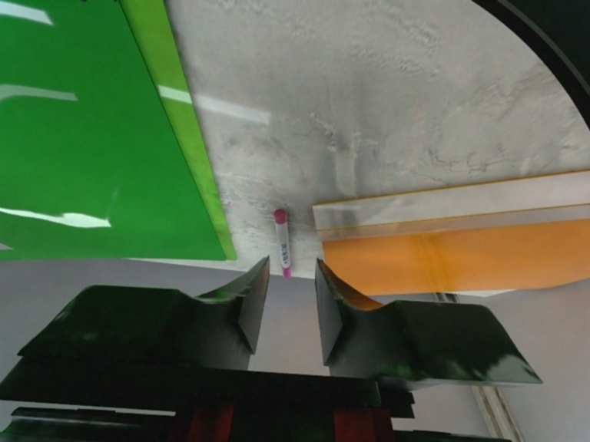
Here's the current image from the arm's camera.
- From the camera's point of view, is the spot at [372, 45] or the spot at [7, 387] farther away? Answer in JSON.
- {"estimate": "spot at [372, 45]"}
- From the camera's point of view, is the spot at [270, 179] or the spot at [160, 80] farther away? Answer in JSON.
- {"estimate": "spot at [270, 179]"}
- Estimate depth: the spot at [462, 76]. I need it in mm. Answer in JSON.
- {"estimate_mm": 75}
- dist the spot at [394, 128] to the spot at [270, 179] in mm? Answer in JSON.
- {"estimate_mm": 73}
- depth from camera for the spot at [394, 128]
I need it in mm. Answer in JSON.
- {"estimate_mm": 93}
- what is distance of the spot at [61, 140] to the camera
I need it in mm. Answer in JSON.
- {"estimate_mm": 94}
